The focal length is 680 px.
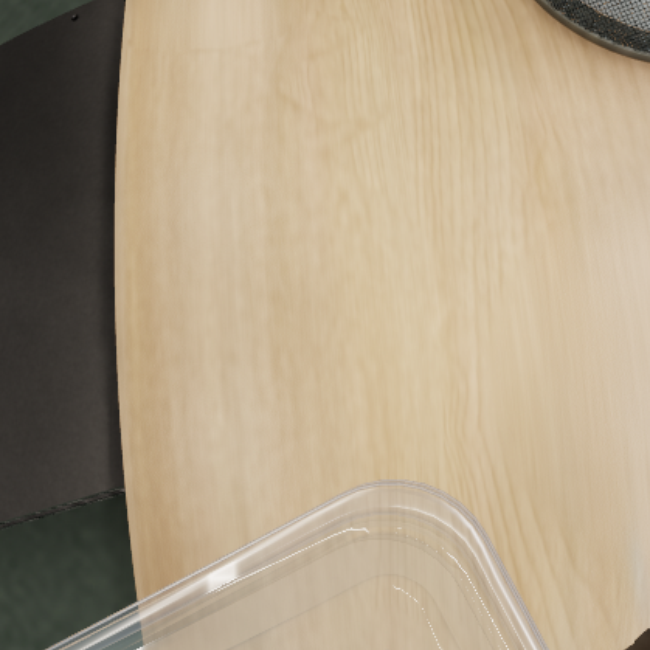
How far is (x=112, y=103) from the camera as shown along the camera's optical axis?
2.159 feet

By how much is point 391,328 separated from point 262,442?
0.303ft

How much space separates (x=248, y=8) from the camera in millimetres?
414

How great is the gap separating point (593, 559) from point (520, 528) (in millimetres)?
44

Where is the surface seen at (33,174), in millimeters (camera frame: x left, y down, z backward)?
(303, -165, -657)

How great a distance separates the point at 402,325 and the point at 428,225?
0.06 meters

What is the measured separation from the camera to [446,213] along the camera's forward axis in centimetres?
36.9

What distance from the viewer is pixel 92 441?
23.34 inches

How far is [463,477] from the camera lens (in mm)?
341

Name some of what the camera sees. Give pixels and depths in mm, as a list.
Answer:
- dark grey mesh trash bin (594, 24): 359 mm
- clear plastic container (115, 643): 123 mm

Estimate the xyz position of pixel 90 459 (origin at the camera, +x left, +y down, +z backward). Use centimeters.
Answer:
(21.7, 11.8, -59.0)

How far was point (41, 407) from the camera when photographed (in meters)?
0.61

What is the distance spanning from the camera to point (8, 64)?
27.31 inches

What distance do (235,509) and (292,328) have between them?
10.3 centimetres

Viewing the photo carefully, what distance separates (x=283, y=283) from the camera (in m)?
0.37
